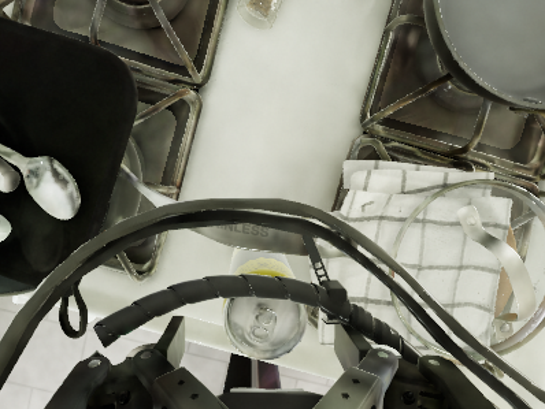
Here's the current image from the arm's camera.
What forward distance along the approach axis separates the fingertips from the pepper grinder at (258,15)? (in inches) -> 4.8 in.
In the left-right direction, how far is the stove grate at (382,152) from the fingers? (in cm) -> Right 12.4 cm.
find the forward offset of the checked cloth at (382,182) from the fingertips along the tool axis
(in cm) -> 8.8 cm.
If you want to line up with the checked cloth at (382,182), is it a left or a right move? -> Right.
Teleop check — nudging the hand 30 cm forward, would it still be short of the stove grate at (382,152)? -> Nope.
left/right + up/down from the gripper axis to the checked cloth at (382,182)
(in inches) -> Right 4.5 in / up 3.3 in.
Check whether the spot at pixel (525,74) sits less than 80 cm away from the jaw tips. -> Yep.
